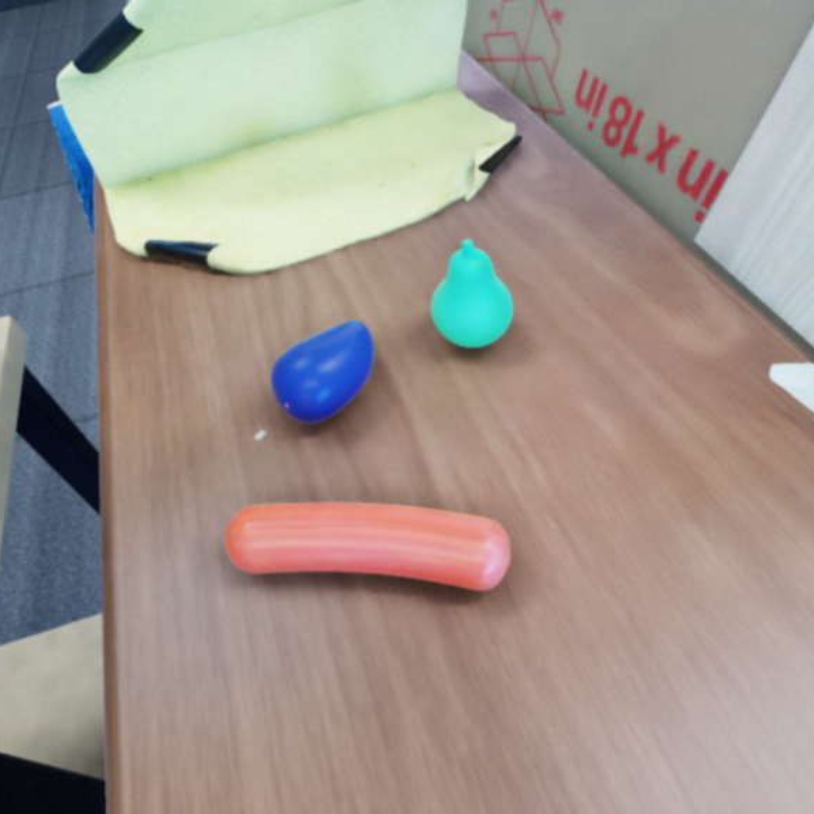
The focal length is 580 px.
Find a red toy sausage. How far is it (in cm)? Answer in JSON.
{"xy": [373, 530], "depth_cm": 21.7}
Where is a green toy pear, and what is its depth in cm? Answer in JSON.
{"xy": [467, 291], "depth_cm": 27.6}
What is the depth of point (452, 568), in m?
0.211
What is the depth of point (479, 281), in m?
0.273
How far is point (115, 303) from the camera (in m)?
0.358
